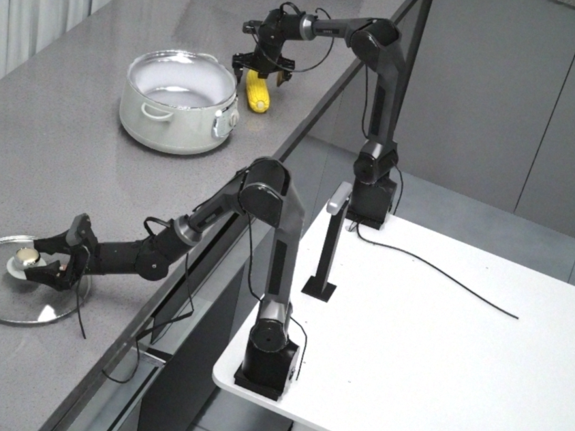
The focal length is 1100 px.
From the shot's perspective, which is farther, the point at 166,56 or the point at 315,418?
the point at 166,56

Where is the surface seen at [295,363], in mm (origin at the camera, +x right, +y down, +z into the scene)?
(14, 269, 1996)

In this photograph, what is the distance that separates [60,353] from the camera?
184.7 cm

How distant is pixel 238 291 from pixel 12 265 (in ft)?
2.837

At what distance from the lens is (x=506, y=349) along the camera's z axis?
2.217 metres

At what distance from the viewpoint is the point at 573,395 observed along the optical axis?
2.146 metres

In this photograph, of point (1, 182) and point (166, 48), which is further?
point (166, 48)

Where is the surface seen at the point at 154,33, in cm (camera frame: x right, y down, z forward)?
(-33.4, -45.8, 277.0)

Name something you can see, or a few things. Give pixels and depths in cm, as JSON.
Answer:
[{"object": "pale pot", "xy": [153, 103], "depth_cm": 227.6}, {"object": "yellow corn", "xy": [257, 97], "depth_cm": 252.9}]

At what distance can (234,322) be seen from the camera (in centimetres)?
281.1

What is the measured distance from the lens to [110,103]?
2.478 m

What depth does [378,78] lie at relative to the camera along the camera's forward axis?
2.274 m

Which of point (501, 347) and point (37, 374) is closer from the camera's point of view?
point (37, 374)

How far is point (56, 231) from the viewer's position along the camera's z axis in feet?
6.874

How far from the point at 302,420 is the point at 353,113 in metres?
1.434

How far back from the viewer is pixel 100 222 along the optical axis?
214.0 cm

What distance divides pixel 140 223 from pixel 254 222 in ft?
1.485

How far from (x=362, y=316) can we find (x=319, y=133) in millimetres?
808
